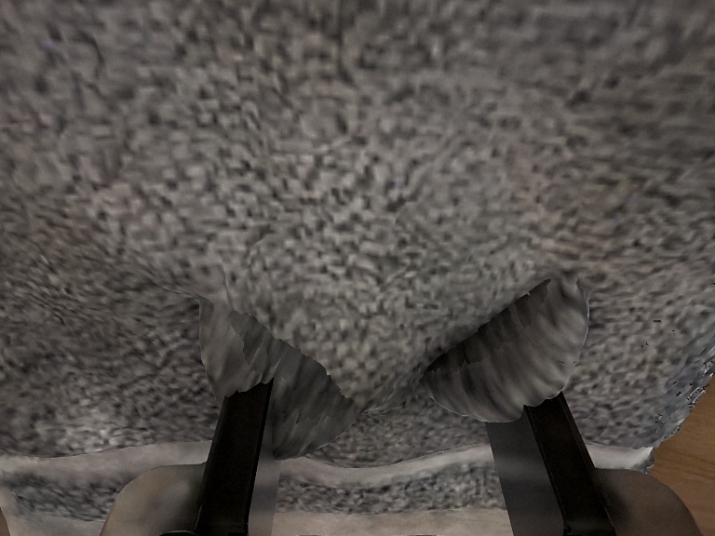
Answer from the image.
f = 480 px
Please report the distance between the lens and pixel column 469, row 306.
About 8.3 cm from the camera.
Could you estimate how far pixel column 570, row 251 is from the camera?
7.8 cm from the camera.
what depth is pixel column 430, row 124 at
Estimated at 6.4 cm.
I'd like to know how much farther pixel column 480, row 341 is than pixel column 543, row 4 from where the camera is.
It's 3.0 cm farther away.
What's the camera depth reading for pixel column 386, row 355?
Pixel column 386, row 355 sits about 8.5 cm away.
Where along the depth axis is pixel column 276, row 192, counting from the camera?
It's roughly 7.0 cm from the lens.
